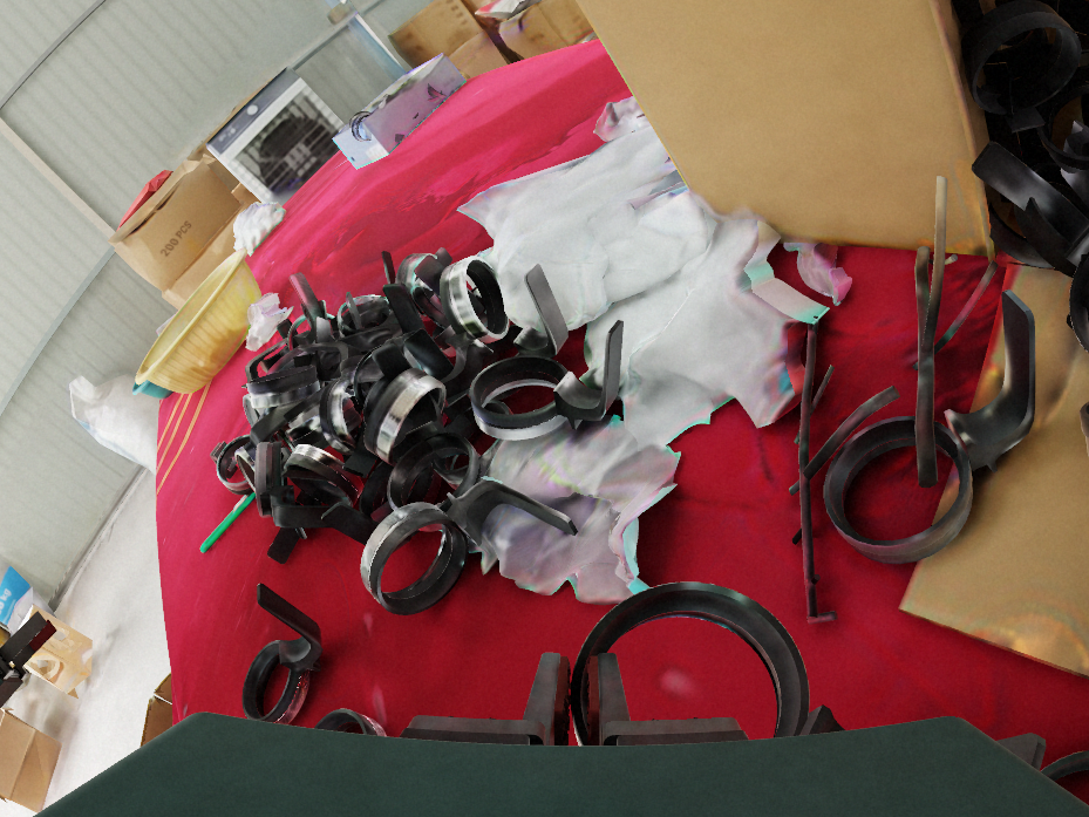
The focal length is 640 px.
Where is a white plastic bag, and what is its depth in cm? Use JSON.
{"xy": [689, 327], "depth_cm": 39.1}
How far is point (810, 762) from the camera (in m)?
0.09
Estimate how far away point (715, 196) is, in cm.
43.4
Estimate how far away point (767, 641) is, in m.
0.19
